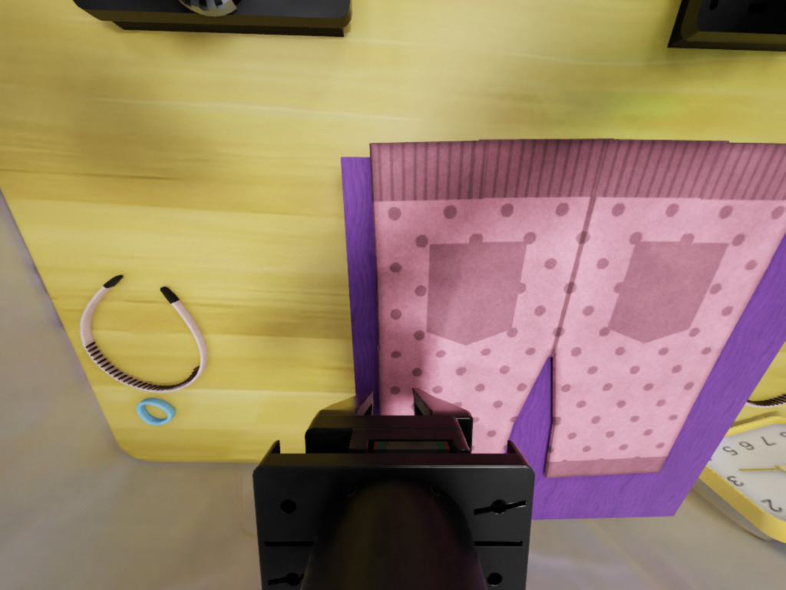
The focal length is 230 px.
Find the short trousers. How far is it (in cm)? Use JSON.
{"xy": [487, 236], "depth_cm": 15.7}
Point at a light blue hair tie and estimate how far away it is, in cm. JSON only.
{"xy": [150, 420], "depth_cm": 32.0}
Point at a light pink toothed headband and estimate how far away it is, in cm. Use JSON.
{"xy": [87, 344], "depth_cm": 27.8}
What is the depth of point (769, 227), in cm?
15.8
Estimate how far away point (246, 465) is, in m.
0.365
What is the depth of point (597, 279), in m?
0.168
